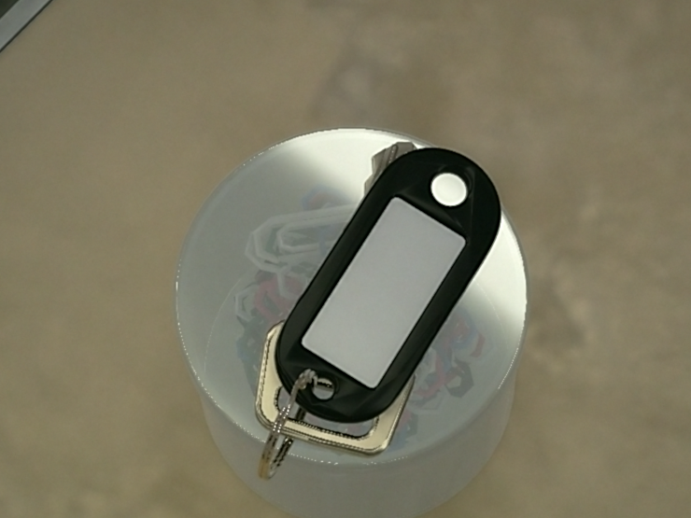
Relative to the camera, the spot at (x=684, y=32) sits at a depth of 43.8 cm.
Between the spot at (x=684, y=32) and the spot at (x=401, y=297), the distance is 10.4 cm.
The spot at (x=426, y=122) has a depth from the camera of 43.4 cm.
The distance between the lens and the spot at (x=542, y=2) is 44.1 cm.
